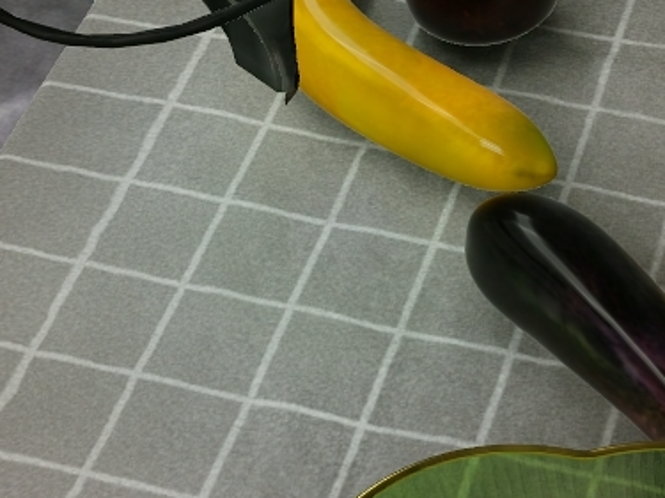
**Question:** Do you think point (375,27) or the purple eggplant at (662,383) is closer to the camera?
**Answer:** the purple eggplant at (662,383)

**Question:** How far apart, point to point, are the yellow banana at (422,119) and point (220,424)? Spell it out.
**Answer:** one hundred fifty-one millimetres

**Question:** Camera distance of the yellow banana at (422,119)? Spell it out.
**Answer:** eight hundred eighty-six millimetres

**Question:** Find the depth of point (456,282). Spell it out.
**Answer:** eight hundred fifty-eight millimetres

